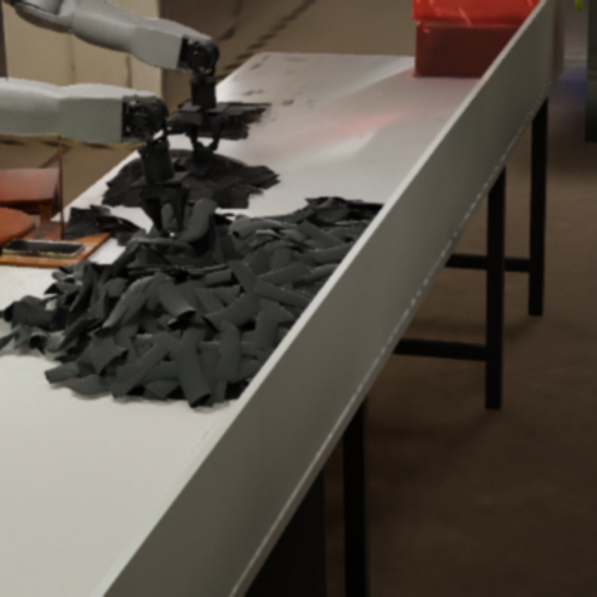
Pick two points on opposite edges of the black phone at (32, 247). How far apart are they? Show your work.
Actual span ~ 17.1 cm
Opposite edges: (4, 246), (83, 251)
Apparent span = sqrt((83 - 4)**2 + (251 - 246)**2) = 79 px
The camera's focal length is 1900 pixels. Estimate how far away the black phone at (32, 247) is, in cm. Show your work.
Distance = focal length * actual span / apparent span = 1900 * 17.1 / 79 = 411.3 cm
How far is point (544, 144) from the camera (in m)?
5.405
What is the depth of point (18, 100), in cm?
352.5
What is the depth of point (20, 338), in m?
3.519
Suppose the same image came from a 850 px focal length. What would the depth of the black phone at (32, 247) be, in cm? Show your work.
Distance = focal length * actual span / apparent span = 850 * 17.1 / 79 = 184.0 cm
